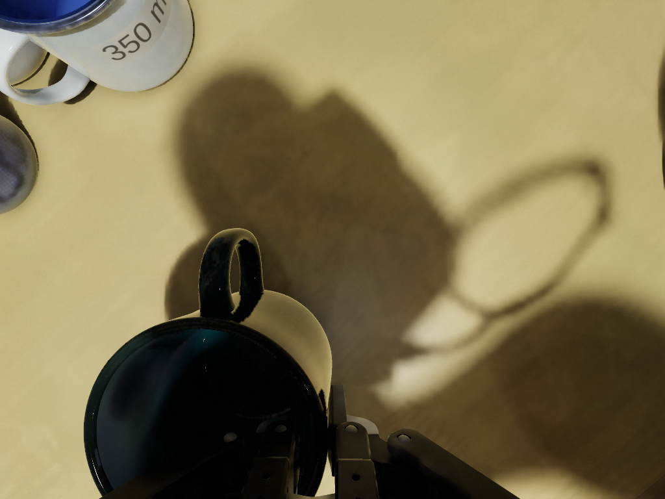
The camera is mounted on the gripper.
- Which is nearest the camera out of the spot at (7, 442) and the spot at (81, 36)?
= spot at (81, 36)
- From where this photo was taken, how far away is the spot at (607, 200), in inches? Just the number.
= 10.3
- Estimate the distance that separates the spot at (599, 272) and the spot at (7, 442). Measure in inches. Just the number.
= 18.6
- depth of the spot at (429, 308)
Measure in inches. Just the number.
= 10.3
